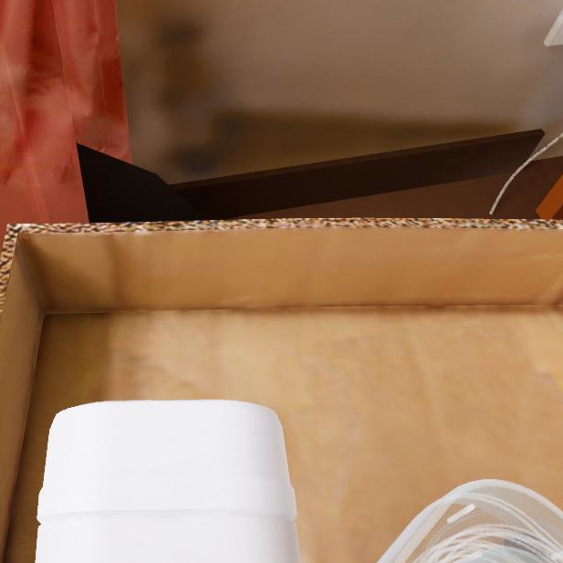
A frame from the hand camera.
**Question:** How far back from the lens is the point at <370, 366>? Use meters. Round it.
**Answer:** 0.28 m

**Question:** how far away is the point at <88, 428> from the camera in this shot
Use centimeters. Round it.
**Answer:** 10 cm

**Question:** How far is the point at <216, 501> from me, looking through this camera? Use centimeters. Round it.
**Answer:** 9 cm

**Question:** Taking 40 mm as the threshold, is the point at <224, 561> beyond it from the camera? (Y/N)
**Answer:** Y

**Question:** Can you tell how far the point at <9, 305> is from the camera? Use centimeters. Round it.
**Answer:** 21 cm

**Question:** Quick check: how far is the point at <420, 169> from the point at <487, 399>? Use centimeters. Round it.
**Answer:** 84 cm

